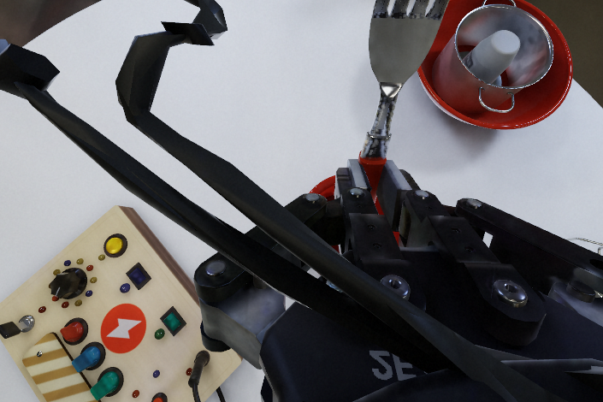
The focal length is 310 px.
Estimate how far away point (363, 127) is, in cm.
36.1
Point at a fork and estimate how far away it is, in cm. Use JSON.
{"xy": [399, 57], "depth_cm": 12.1}
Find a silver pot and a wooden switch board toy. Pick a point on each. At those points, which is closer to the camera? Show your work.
Silver pot: at (529, 35), depth ≈ 32.1 cm
Wooden switch board toy: at (105, 375), depth ≈ 27.0 cm
Comparison: 27.0 < 32.1
Closer: wooden switch board toy
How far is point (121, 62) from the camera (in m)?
0.39
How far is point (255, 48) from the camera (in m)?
0.39
